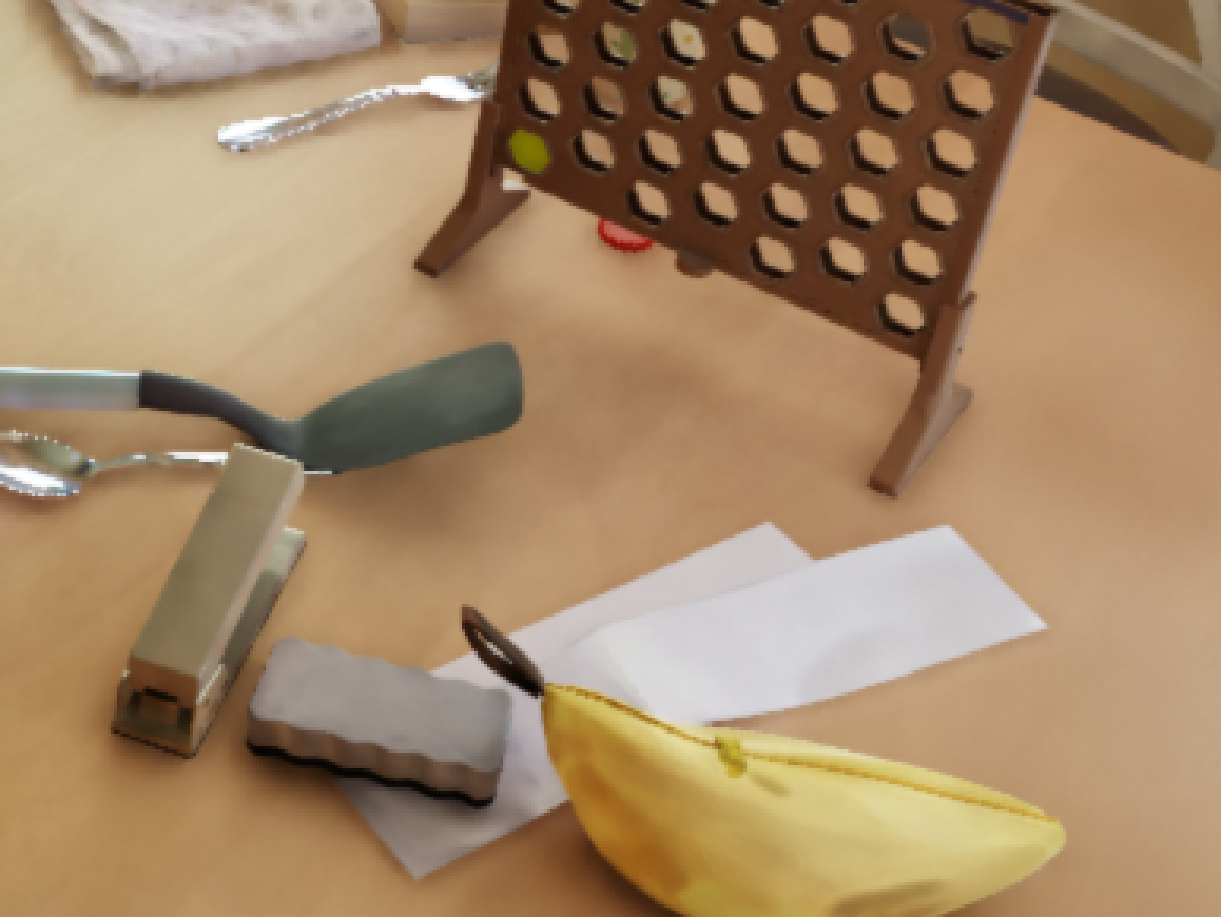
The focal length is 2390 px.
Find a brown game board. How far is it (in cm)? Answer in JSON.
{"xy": [994, 131], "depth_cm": 107.2}
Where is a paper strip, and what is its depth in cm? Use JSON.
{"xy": [760, 627], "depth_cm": 106.0}
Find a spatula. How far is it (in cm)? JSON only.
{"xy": [482, 377], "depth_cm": 111.9}
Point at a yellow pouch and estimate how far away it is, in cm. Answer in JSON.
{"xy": [795, 842], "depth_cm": 90.0}
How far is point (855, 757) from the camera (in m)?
0.929
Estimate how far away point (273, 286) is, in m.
1.231
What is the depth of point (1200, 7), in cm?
191.3
